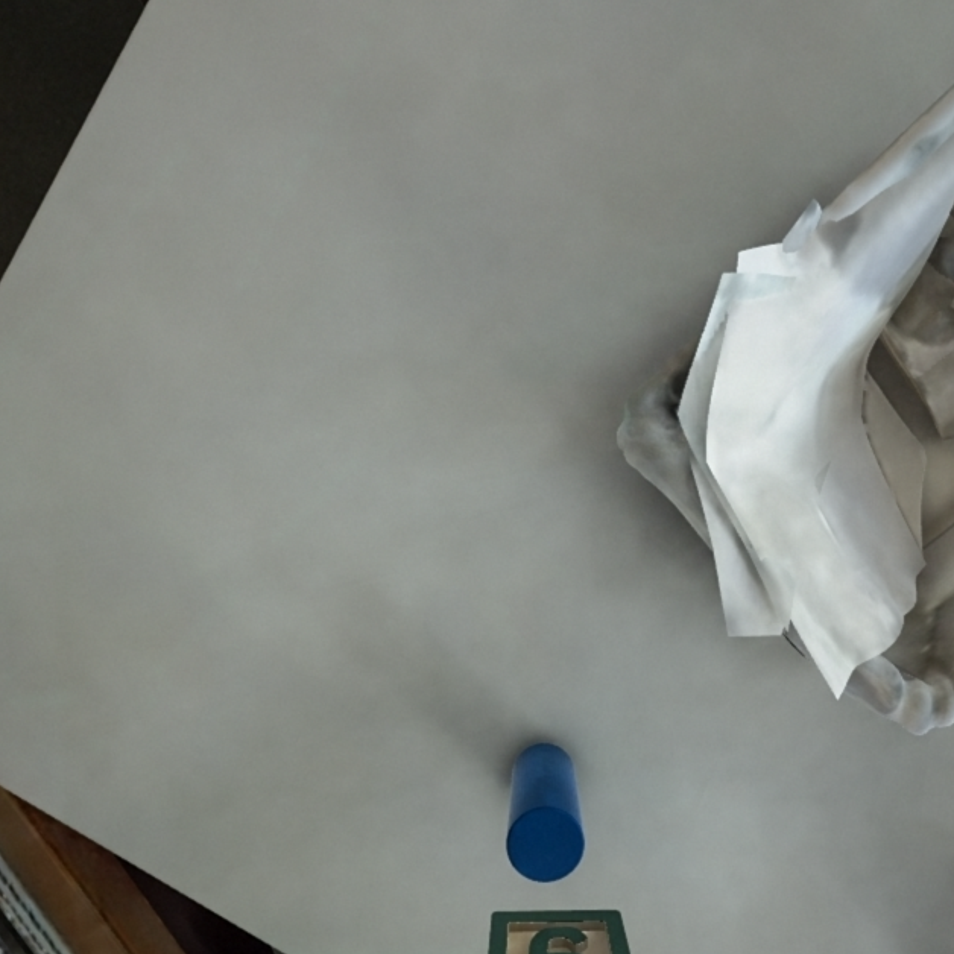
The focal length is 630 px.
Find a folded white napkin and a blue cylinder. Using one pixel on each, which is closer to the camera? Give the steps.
Folded white napkin: pixel (770, 407), depth ≈ 18.9 cm
Blue cylinder: pixel (559, 830), depth ≈ 22.7 cm
Comparison: 18.9 < 22.7
Closer: folded white napkin
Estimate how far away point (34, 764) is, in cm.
29.0
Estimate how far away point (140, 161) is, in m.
0.266
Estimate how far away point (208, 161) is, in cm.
26.6
